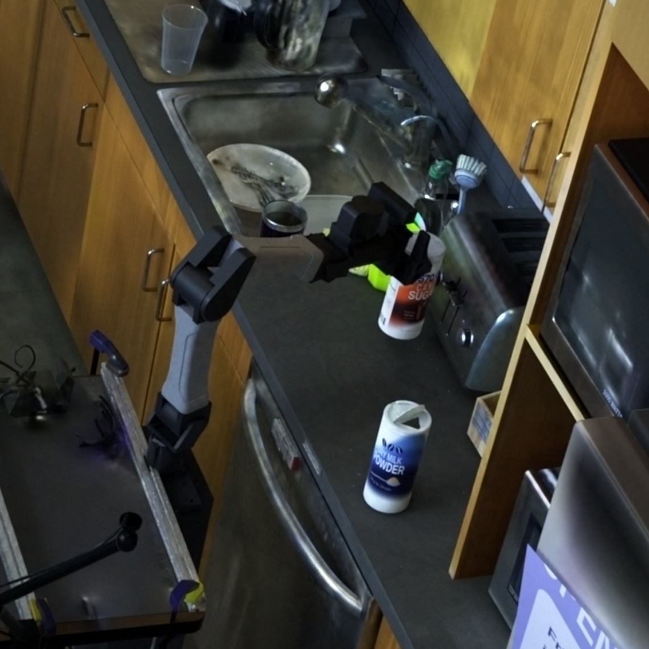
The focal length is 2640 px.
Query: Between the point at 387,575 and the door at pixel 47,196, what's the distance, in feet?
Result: 6.1 ft
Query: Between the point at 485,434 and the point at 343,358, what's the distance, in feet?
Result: 1.0 ft
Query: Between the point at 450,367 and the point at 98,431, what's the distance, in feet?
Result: 2.1 ft
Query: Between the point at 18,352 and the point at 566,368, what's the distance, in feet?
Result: 7.4 ft
